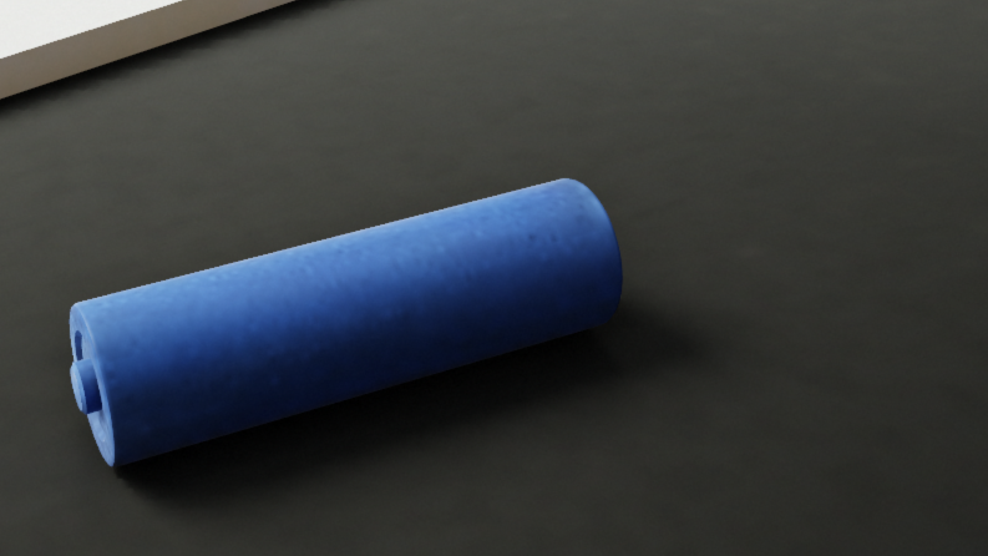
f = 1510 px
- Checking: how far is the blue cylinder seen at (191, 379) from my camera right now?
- 0.127 metres
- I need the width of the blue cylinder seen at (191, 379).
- 0.014 metres
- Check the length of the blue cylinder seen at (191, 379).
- 0.051 metres
